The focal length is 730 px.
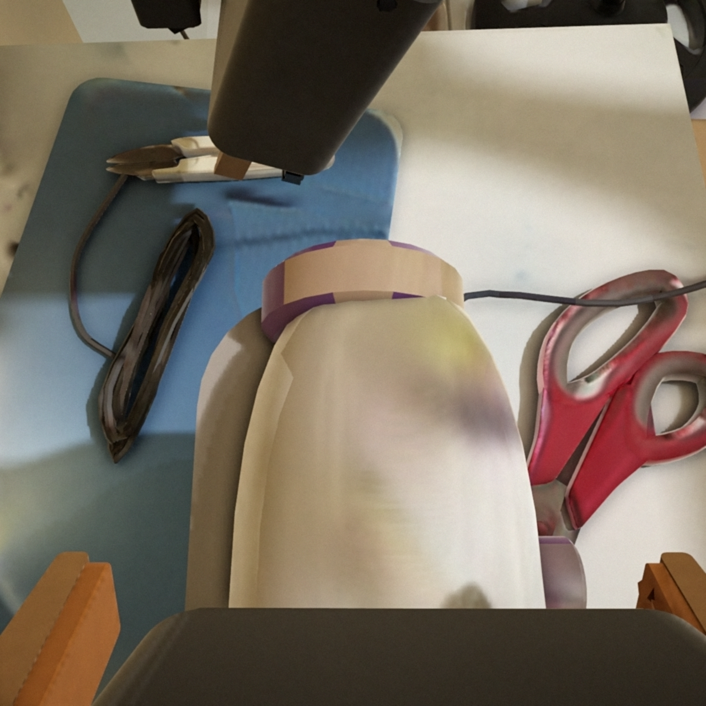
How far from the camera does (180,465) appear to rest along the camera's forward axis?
326mm

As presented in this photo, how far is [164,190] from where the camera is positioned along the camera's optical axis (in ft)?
1.222

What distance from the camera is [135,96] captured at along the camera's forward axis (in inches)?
15.42

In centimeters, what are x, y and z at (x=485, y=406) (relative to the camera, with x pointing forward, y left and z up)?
(13.9, -2.5, -1.0)

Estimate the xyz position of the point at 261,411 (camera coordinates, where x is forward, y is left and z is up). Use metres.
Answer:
(0.144, 0.018, -0.012)

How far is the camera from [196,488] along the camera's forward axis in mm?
157

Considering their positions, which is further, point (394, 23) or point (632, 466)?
point (632, 466)

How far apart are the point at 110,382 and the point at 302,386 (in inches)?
8.27

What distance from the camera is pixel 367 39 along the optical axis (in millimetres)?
199

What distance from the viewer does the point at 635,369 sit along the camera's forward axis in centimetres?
33.1

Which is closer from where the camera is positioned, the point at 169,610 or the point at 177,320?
the point at 169,610

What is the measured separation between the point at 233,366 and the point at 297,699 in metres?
0.147

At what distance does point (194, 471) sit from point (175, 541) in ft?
0.563

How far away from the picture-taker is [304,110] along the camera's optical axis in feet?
0.747

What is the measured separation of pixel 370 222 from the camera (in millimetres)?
365

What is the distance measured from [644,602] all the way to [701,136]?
1166 mm
